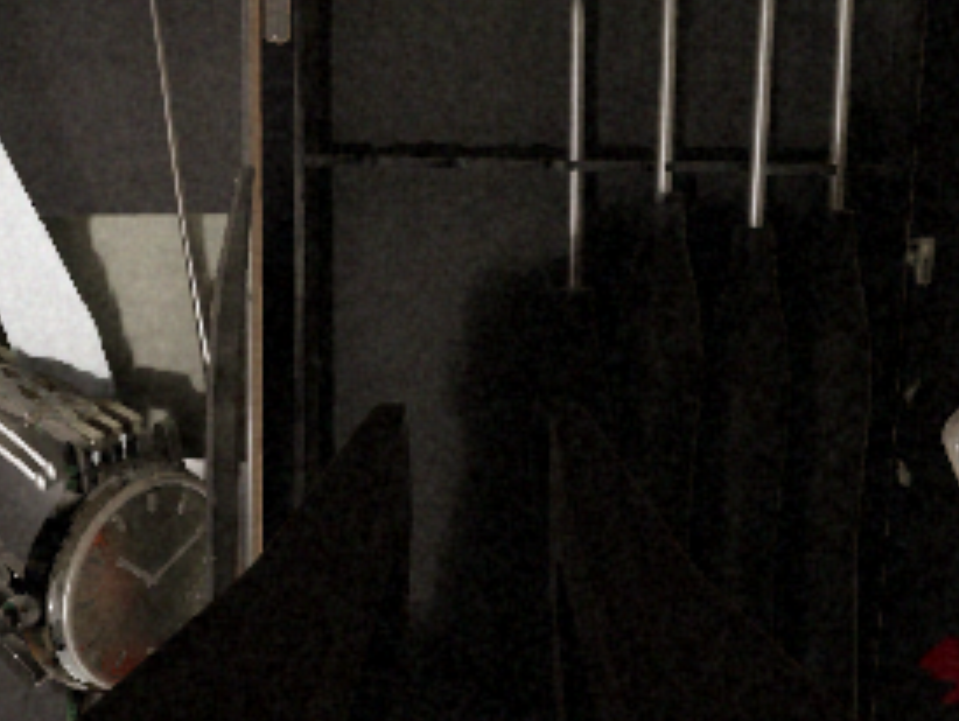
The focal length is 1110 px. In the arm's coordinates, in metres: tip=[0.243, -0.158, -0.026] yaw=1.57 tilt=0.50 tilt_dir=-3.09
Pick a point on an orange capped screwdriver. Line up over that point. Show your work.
Orange capped screwdriver: at (659, 432)
Where the gripper would land: (489, 384)
Gap right in the image ≈ 0.021 m
Gap up in the image ≈ -0.004 m
Image right, in the arm's axes = (cos(yaw), sin(yaw)) = (cos(1.57), sin(1.57)) = (0.001, 1.000)
Image up, in the arm's axes = (-sin(yaw), cos(yaw)) = (-1.000, 0.001)
Move = gap right × image right + gap up × image up = 0.021 × (0.001, 1.000) + (-0.004) × (-1.000, 0.001) = (0.004, 0.021) m
Target = tip + move = (0.243, -0.158) + (0.004, 0.021) = (0.247, -0.137) m
Distance to move = √(0.004² + 0.021²) = 0.021 m
Lined up to begin with (within 0.02 m)? 0.021 ≥ 0.02, so no
